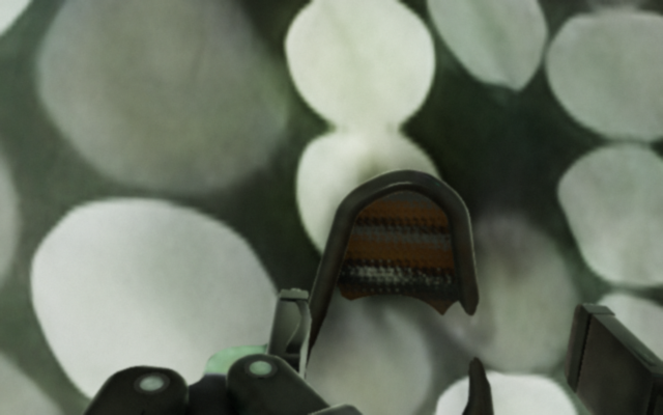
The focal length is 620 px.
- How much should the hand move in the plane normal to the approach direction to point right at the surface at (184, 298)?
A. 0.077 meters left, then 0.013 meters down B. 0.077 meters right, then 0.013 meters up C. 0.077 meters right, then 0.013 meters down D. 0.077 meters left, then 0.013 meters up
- A.
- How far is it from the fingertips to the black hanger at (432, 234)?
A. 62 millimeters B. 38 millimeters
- B.
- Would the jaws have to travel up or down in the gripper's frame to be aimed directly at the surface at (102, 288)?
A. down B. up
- A.
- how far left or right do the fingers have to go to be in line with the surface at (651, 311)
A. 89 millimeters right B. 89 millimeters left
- A.
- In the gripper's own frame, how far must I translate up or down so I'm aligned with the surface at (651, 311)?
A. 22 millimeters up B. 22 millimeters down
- B.
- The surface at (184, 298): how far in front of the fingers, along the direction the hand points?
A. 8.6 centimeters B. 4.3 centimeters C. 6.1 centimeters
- B.
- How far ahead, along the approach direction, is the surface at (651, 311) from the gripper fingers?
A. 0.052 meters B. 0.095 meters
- A.
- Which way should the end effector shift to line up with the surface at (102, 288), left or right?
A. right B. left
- B.
